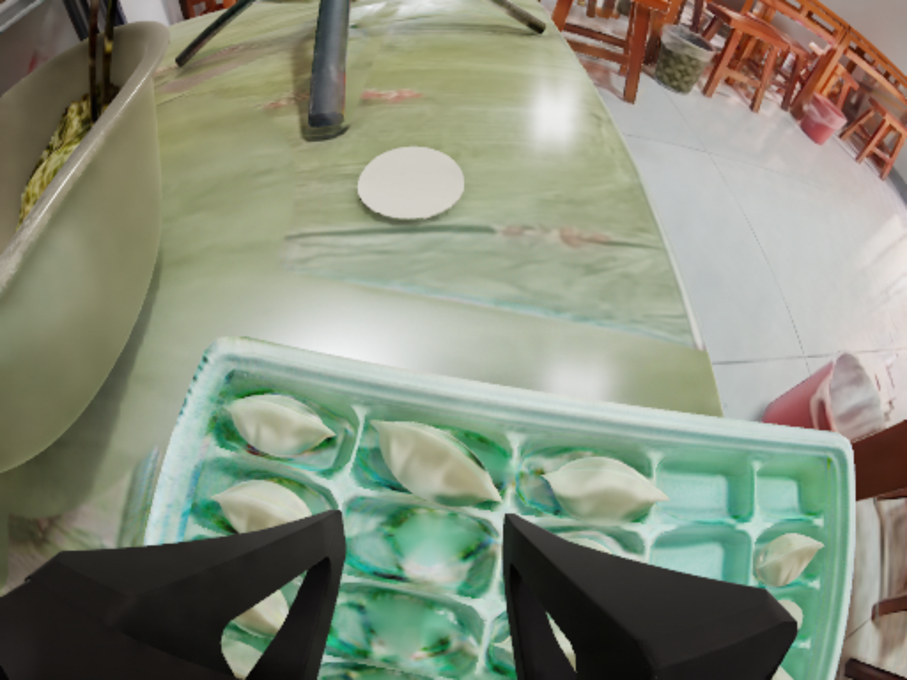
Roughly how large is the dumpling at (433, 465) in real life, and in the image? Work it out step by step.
Actual span ≈ 5.1 cm
Edges: (379, 438), (503, 499)
Span in pixels = √((503 − 379)² + (499 − 438)²) = 138 px
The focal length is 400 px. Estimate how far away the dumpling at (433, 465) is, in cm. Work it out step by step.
Depth = focal length × actual span ÷ span in pixels = 400 × 5.1 ÷ 138 = 14.8 cm
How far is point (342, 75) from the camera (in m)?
0.243
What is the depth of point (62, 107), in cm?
16.2
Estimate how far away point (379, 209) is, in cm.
21.7
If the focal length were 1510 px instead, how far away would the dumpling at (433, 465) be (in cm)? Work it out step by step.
Depth = focal length × actual span ÷ span in pixels = 1510 × 5.1 ÷ 138 = 55.8 cm
